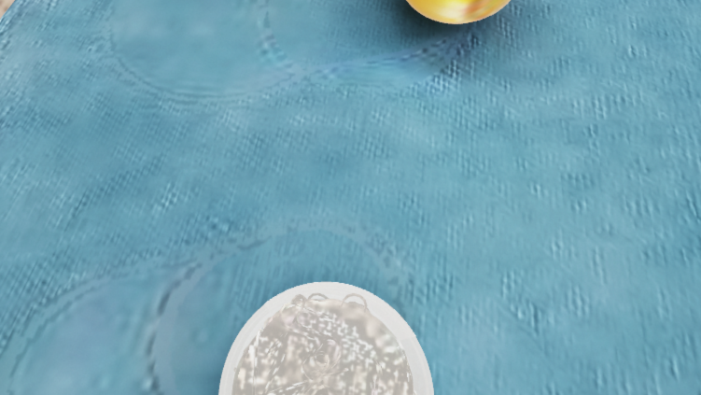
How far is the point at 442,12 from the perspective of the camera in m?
0.193

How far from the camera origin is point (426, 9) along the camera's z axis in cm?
19.6

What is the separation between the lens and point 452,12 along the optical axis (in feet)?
0.628

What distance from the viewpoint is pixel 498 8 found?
0.648ft
